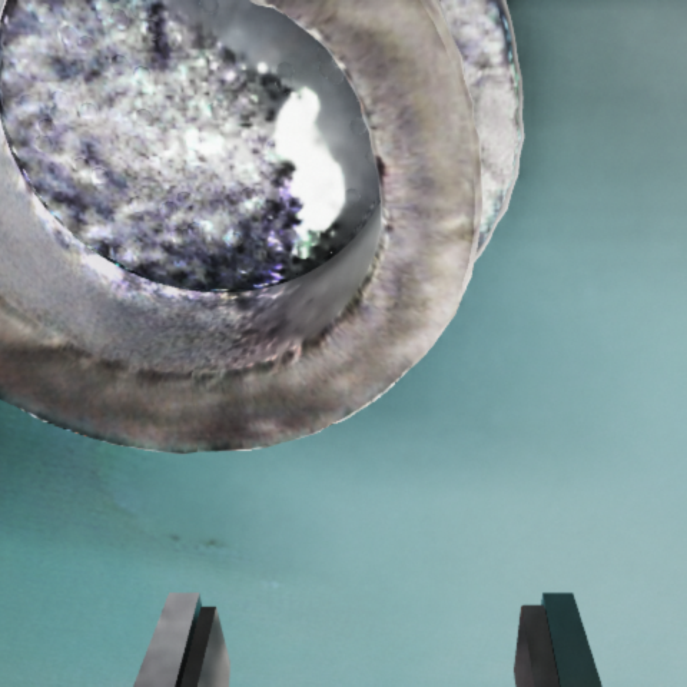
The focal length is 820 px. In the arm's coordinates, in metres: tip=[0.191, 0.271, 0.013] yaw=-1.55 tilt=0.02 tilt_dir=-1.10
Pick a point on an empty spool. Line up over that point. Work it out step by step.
Empty spool: pixel (140, 378)
Going straight down, the gripper lands at: (374, 335)
Error right in the picture ≈ -0.039 m
Error up in the picture ≈ 0.017 m, after correcting for the viewing angle (in raw pixels, the point is below the landing spot)
Picture right, in the arm's axes = (cos(yaw), sin(yaw)) = (cos(-1.55), sin(-1.55)) = (0.021, -1.000)
Picture up, in the arm's axes = (-sin(yaw), cos(yaw)) = (1.000, 0.021)
Move = error right * picture right + error up * picture up = -0.039 * (0.021, -1.000) + 0.017 * (1.000, 0.021) = (0.016, 0.039) m
New position = tip + move = (0.191, 0.271) + (0.016, 0.039) = (0.207, 0.310) m
Distance to move = sqrt(0.016^2 + 0.039^2) = 0.042 m
Lined up to begin with (within 0.02 m)? 0.042 >= 0.02, so no
